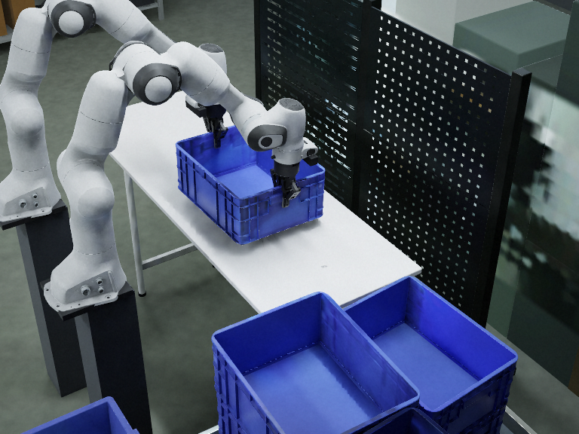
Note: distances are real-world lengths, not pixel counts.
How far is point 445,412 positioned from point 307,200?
823 millimetres

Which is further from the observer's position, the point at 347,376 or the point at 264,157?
the point at 264,157

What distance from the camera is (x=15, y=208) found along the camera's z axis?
2698 mm

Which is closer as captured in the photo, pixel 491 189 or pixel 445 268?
pixel 491 189

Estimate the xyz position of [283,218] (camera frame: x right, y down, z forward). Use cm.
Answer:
(-1.7, 0.3, 263.7)

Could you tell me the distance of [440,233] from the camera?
292.7 centimetres

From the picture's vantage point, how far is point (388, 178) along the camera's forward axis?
3.062 meters

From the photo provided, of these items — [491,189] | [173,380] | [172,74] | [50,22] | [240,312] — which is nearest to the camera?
[172,74]

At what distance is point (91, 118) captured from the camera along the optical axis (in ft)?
6.956

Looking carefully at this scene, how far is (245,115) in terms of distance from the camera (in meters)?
2.406

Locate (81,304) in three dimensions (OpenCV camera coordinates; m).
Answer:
(-0.558, 0.235, 2.349)

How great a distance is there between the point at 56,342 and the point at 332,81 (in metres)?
1.333

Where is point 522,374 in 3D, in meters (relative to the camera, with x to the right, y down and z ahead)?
(0.869, 0.590, 3.276)

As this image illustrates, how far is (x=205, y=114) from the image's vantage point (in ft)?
8.943

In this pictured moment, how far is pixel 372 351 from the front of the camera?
6.613 feet

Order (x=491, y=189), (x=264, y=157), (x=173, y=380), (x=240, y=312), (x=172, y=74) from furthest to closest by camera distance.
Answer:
1. (x=240, y=312)
2. (x=173, y=380)
3. (x=264, y=157)
4. (x=491, y=189)
5. (x=172, y=74)

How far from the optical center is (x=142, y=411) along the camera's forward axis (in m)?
2.691

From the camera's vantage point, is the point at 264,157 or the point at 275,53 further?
the point at 275,53

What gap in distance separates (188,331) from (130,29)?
136.8 centimetres

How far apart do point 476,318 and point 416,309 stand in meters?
0.515

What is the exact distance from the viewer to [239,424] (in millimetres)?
2044

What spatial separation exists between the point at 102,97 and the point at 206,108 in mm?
688

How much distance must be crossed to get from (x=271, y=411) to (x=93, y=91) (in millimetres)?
870
